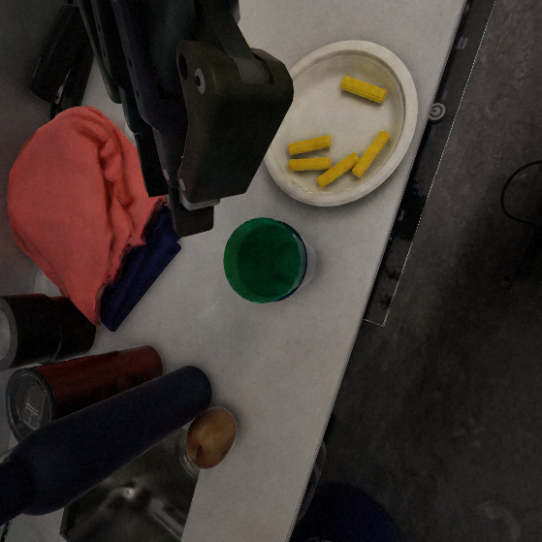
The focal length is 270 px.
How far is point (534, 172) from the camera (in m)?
0.956
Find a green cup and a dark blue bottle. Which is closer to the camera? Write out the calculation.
Green cup: pixel (269, 243), depth ≈ 30.1 cm
Dark blue bottle: pixel (114, 421), depth ≈ 26.6 cm
Depths: 26.6 < 30.1
Answer: dark blue bottle
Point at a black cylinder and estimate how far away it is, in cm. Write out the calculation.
Location: (38, 335)
Edges: (17, 293), (21, 367)
Span in pixels = √((21 − 17)² + (367 − 293)²) = 74 px
Real span ≈ 11.0 cm
Depth = focal length × real span / span in pixels = 270 × 11.0 / 74 = 40.1 cm
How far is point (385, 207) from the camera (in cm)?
30.0
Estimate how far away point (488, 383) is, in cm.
101.6
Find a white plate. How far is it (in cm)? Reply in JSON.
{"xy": [321, 69], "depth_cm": 31.0}
